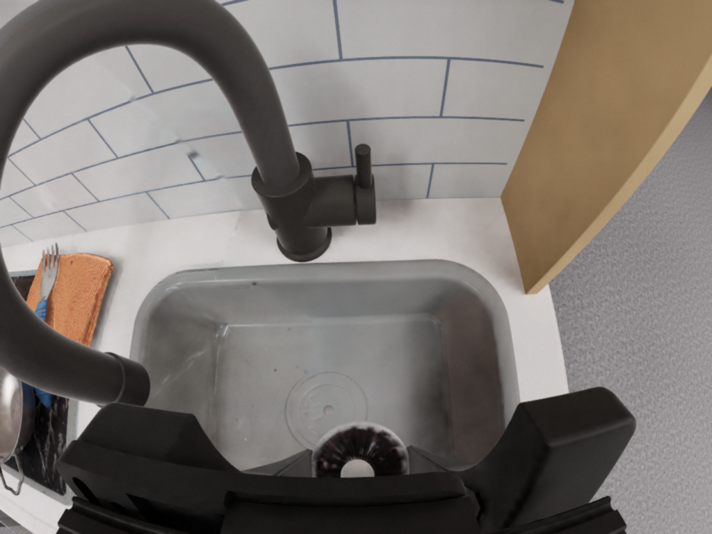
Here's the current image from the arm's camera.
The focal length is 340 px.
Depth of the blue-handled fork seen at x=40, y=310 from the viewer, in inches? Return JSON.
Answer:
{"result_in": 7.5}
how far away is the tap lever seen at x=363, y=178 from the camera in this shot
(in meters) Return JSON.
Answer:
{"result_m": 0.168}
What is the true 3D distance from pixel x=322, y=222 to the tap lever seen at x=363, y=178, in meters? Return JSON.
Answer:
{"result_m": 0.034}
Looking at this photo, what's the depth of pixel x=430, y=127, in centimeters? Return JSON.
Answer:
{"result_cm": 17.4}
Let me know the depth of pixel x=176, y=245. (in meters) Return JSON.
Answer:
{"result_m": 0.231}
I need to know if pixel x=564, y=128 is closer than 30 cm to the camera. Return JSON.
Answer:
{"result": true}
